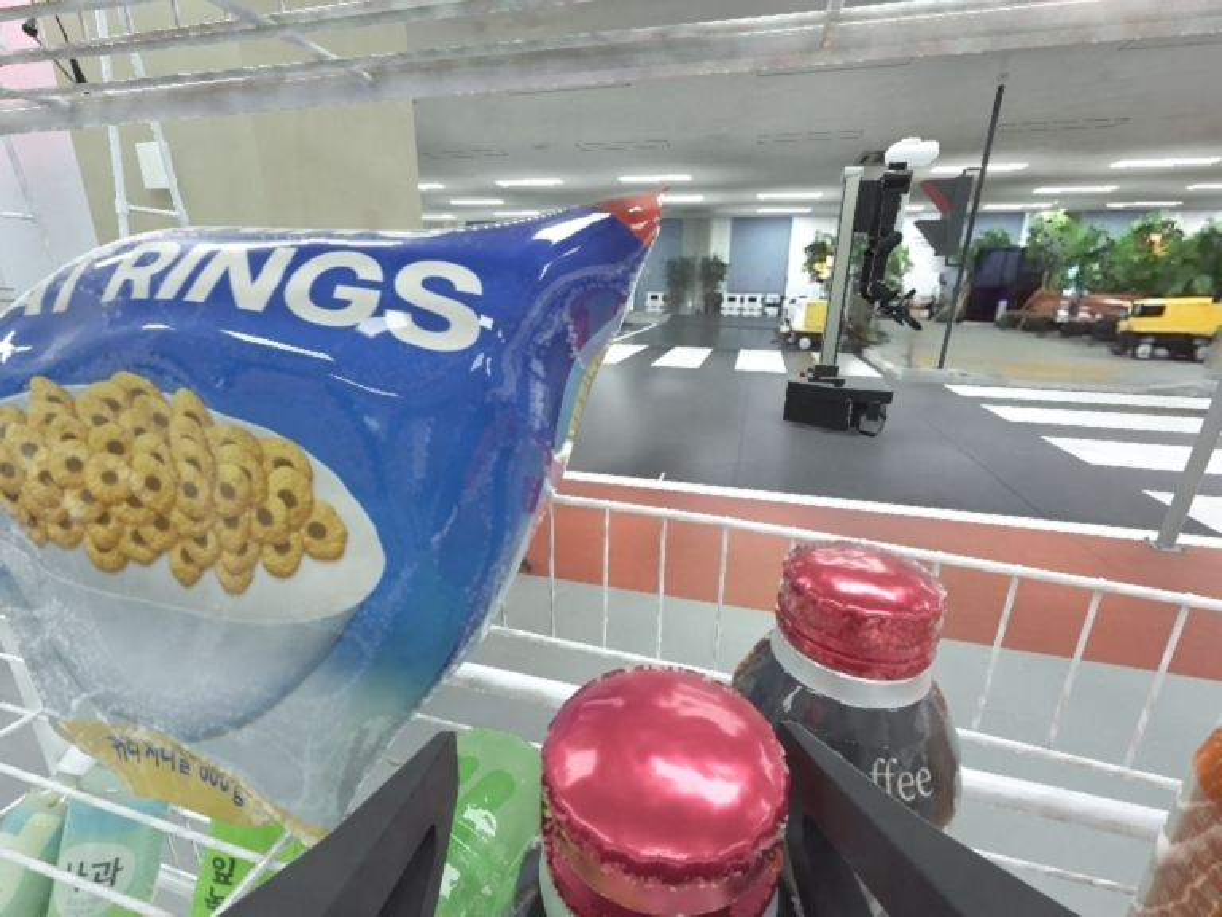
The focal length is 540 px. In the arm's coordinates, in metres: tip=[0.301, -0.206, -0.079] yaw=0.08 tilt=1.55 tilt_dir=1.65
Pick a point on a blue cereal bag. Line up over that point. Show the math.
Blue cereal bag: at (190, 459)
Spot straight below the gripper: (615, 773)
Error right in the picture ≈ -0.136 m
Error up in the picture ≈ 0.087 m
Picture right, in the arm's axes = (cos(yaw), sin(yaw)) = (cos(0.08), sin(0.08)) = (0.997, 0.080)
Picture up, in the arm's axes = (-sin(yaw), cos(yaw)) = (-0.080, 0.997)
Move = error right · picture right + error up · picture up = -0.136 · (0.997, 0.080) + 0.087 · (-0.080, 0.997) = (-0.143, 0.076) m
Target = tip + move = (0.301, -0.206) + (-0.143, 0.076) = (0.158, -0.130) m
Length of the move = √((-0.143)² + 0.076²) = 0.162 m
Lined up to begin with (within 0.02 m)? 0.162 ≥ 0.02, so no
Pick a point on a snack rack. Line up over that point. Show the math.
Snack rack: at (909, 32)
Spot straight below the gripper: (615, 773)
Error right in the picture ≈ 0.085 m
Error up in the picture ≈ 0.102 m
Picture right, in the arm's axes = (cos(yaw), sin(yaw)) = (cos(0.08), sin(0.08)) = (0.997, 0.080)
Picture up, in the arm's axes = (-sin(yaw), cos(yaw)) = (-0.080, 0.997)
Move = error right · picture right + error up · picture up = 0.085 · (0.997, 0.080) + 0.102 · (-0.080, 0.997) = (0.077, 0.108) m
Target = tip + move = (0.301, -0.206) + (0.077, 0.108) = (0.378, -0.098) m
Length of the move = √(0.077² + 0.108²) = 0.133 m
Lined up to begin with (within 0.02 m)? 0.133 ≥ 0.02, so no
